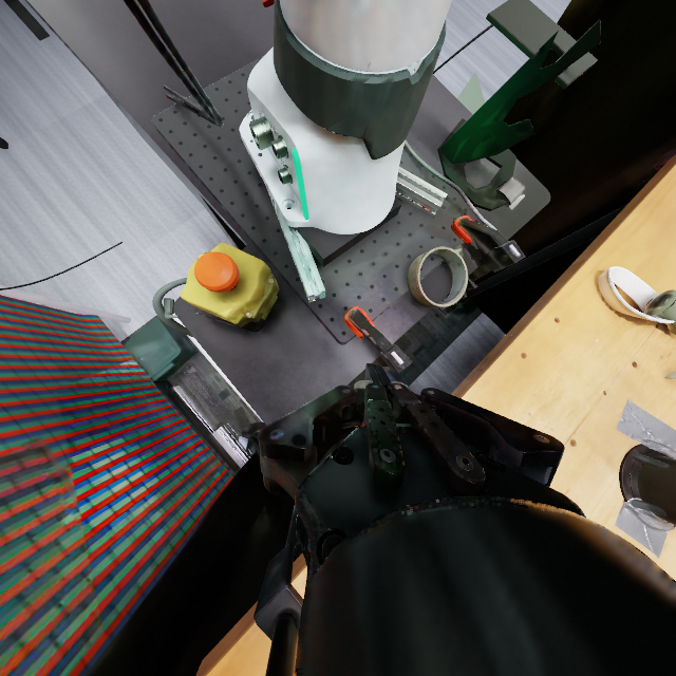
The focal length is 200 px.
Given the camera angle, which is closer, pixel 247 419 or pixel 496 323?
pixel 247 419

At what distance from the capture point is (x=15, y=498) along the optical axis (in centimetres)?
38.7

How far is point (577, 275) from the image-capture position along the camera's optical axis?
1.047 feet

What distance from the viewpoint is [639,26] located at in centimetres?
39.6

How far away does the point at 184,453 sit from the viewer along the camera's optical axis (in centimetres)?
78.2

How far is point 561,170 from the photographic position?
60.7 centimetres

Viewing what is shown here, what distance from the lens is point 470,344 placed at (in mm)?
1198

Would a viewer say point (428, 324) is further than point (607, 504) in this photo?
Yes

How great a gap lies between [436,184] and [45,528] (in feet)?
3.12

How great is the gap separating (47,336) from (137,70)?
842mm

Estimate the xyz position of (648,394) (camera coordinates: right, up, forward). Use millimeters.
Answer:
(453, -83, 299)

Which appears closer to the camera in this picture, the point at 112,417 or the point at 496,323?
the point at 112,417

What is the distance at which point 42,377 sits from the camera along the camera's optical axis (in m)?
0.57

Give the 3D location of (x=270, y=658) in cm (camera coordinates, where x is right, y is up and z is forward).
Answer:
(-6.2, -29.8, 19.0)

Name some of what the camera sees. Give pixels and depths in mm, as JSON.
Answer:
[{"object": "stop button", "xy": [239, 288], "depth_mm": 230}, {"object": "black round holder", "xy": [653, 488], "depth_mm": 258}]

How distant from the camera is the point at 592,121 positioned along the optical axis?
50.9 centimetres

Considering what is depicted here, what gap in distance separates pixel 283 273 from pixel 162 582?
0.66 m

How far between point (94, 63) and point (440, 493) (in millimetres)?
707
